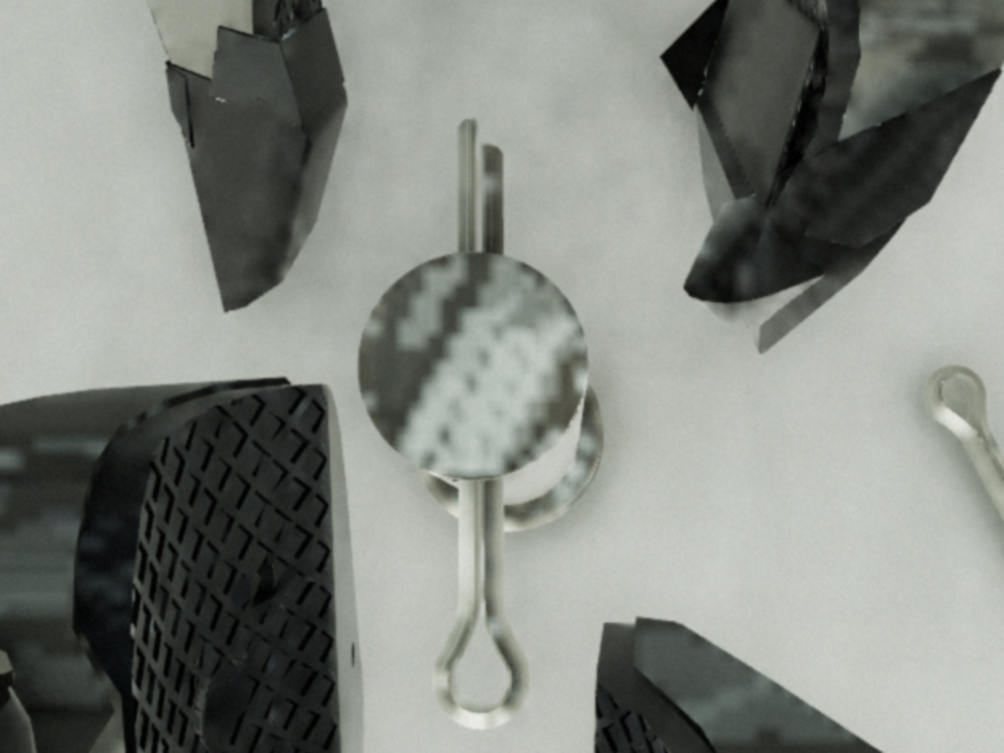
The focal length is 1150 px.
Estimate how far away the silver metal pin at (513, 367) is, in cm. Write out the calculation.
Actual size ≈ 1.9 cm
Endpoints: (407, 459), (575, 315)
Apparent size = √((575 − 407)² + (459 − 315)²) = 221 px
Depth = focal length × actual size ÷ apparent size = 1150 × 1.9 ÷ 221 = 9.9 cm
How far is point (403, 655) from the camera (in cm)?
15.8
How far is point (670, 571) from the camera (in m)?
0.160
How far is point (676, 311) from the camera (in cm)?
16.5
